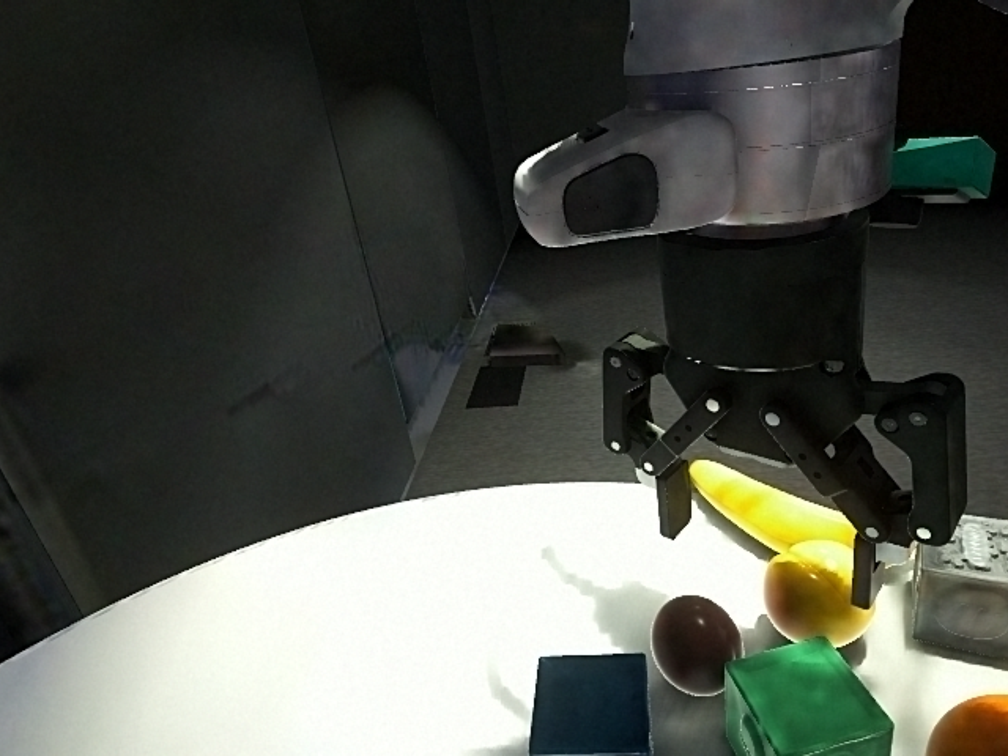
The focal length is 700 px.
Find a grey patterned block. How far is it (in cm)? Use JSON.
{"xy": [999, 564], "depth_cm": 38.0}
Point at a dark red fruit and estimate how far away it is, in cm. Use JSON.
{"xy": [690, 651], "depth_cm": 37.0}
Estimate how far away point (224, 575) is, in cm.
54.9
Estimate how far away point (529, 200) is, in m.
0.222
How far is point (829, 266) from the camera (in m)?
0.233
